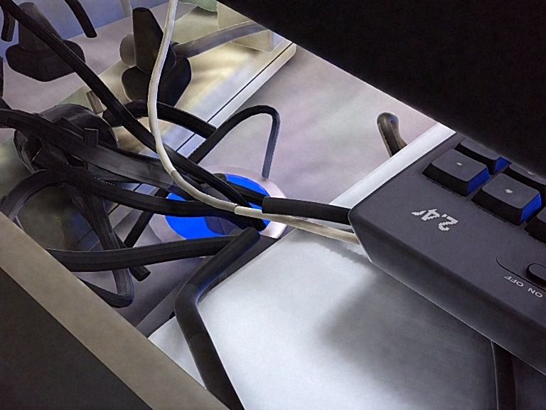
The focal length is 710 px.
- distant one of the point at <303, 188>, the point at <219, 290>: The point at <303, 188>
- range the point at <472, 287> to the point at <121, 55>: 24.7 centimeters
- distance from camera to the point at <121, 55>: 37.7 centimeters
